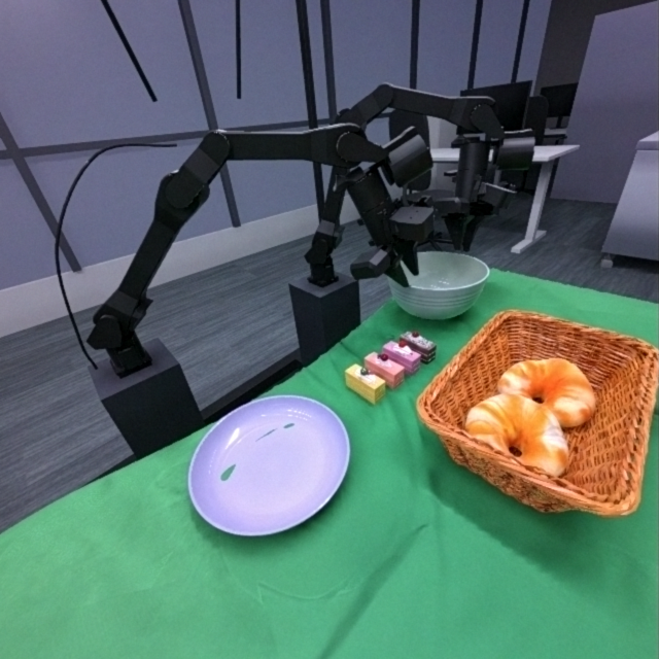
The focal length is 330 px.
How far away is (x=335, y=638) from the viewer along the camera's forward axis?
0.908 feet

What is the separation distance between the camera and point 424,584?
0.304 metres

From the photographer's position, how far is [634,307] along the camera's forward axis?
0.660 meters

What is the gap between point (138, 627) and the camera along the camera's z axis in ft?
0.972

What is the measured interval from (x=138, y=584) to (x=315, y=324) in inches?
25.79

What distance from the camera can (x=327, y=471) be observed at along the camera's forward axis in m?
0.408

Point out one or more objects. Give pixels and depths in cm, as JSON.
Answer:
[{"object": "yellow cake", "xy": [365, 388], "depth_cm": 50.2}, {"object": "light purple plate", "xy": [304, 467], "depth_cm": 41.5}]

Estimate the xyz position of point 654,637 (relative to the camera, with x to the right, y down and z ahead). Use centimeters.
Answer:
(25.9, 24.5, 26.1)

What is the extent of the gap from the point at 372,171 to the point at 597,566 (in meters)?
0.533

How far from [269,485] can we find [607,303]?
0.750 meters

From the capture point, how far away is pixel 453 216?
66.0 centimetres

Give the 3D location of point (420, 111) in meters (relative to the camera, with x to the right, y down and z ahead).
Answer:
(0.175, -0.418, 0.630)

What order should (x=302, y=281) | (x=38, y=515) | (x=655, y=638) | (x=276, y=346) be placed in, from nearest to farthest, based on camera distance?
(x=655, y=638) < (x=38, y=515) < (x=302, y=281) < (x=276, y=346)

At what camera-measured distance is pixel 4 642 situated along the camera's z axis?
29.6cm

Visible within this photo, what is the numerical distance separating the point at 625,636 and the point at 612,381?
0.296 meters

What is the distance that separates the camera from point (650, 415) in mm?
332

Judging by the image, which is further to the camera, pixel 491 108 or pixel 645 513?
pixel 491 108

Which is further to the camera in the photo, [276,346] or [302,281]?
[276,346]
